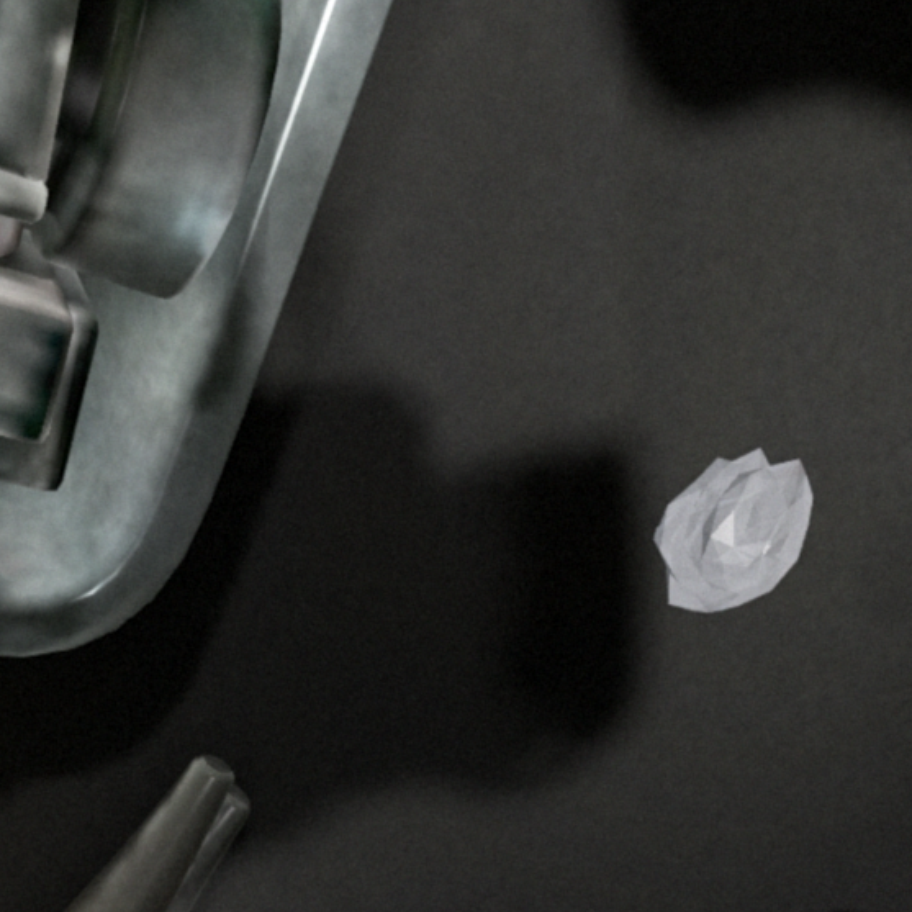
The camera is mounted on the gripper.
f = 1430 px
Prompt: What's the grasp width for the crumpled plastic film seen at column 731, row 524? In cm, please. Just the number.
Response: 2.9

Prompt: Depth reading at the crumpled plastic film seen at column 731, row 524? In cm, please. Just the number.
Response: 25.4

